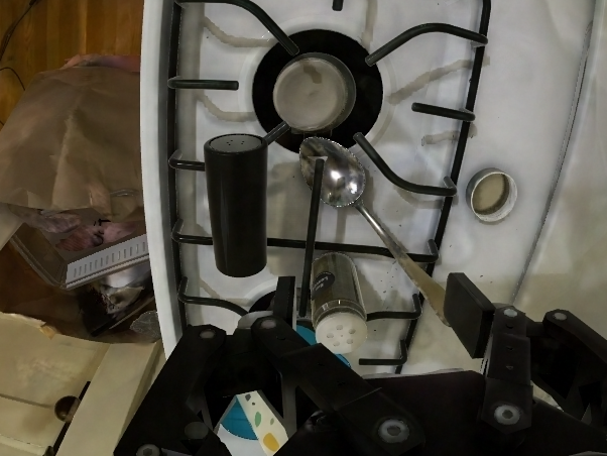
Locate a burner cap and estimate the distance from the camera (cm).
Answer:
[297, 94], 27.6 cm

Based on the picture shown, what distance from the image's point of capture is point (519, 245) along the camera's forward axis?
0.320 metres

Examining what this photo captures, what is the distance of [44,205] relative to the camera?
0.357 m

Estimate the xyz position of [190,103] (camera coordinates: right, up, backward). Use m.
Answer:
(-0.090, 0.098, -0.285)

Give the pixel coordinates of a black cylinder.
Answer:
(229, 198)

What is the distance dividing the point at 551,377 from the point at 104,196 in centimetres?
43.7

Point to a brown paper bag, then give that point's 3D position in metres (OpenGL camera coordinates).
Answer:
(77, 141), at (-0.278, 0.107, -0.409)

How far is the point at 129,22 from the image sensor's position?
102.2 cm

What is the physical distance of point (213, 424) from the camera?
0.101 meters

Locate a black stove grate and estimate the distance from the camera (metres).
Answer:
(401,39), 0.222 metres

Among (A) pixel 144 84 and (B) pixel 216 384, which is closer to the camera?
(B) pixel 216 384

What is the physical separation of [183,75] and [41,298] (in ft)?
1.398

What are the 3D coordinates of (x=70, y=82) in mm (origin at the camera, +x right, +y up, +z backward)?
(-372, 231, -505)

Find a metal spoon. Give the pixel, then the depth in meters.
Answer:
(336, 184), 0.309 meters

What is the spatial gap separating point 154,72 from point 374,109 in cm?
19.9

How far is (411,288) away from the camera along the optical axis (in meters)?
0.349

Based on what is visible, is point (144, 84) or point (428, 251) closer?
point (144, 84)

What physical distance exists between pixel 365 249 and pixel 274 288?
108 mm

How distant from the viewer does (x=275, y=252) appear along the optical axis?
1.142 feet

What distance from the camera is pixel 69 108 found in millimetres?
430

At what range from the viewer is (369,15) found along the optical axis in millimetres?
262
